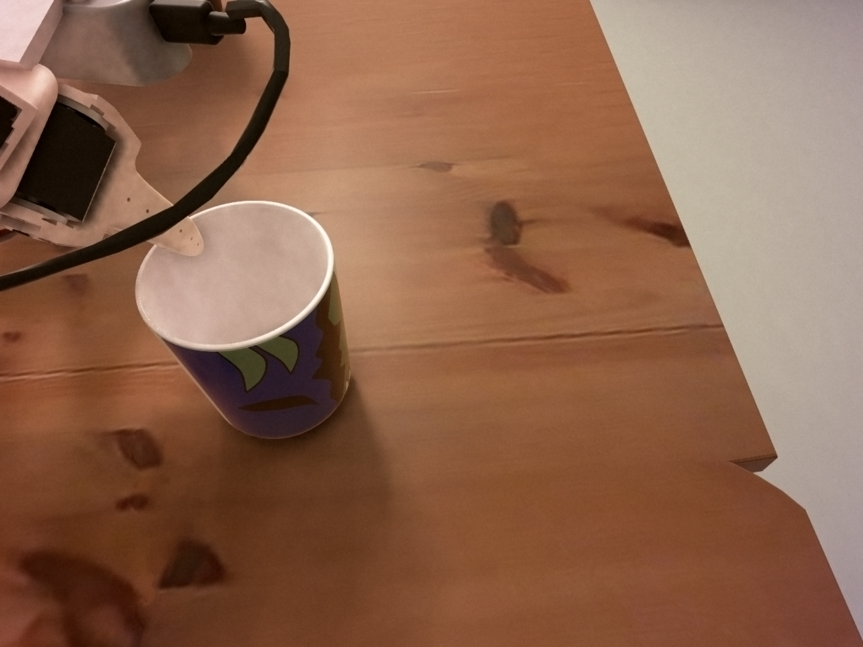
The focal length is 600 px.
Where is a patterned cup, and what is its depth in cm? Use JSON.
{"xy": [268, 257], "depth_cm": 29.9}
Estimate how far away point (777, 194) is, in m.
1.444
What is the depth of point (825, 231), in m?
1.372
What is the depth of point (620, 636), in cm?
25.7
